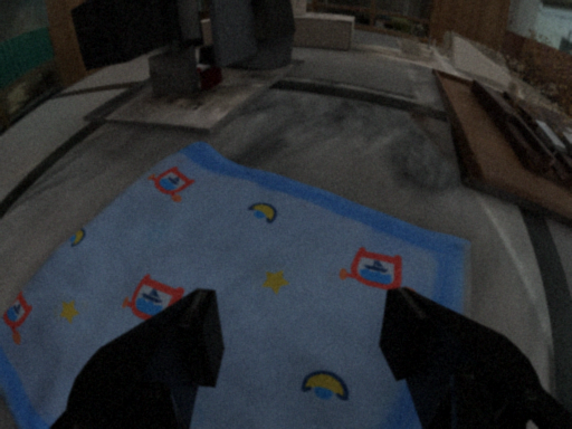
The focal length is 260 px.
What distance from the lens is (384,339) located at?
3.22 inches

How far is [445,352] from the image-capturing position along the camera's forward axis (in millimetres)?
50

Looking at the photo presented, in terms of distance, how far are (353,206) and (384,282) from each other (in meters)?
0.06

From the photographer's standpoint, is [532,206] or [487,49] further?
[487,49]

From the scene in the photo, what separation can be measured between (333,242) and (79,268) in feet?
0.56

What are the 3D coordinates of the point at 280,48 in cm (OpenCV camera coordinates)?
(-0.9, -29.1, 39.1)

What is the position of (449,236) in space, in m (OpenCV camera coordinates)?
(0.116, 0.015, 0.159)

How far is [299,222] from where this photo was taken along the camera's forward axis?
171mm

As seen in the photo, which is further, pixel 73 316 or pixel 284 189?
pixel 284 189

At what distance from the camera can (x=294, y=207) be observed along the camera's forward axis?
179 millimetres

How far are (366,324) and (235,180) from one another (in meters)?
0.14

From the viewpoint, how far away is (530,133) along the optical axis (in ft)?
0.73

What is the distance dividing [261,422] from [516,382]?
103 millimetres

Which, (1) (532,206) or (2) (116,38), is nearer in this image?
(1) (532,206)

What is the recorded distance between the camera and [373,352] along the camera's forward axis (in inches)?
4.39

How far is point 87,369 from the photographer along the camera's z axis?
34mm

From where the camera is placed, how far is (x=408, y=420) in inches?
3.28
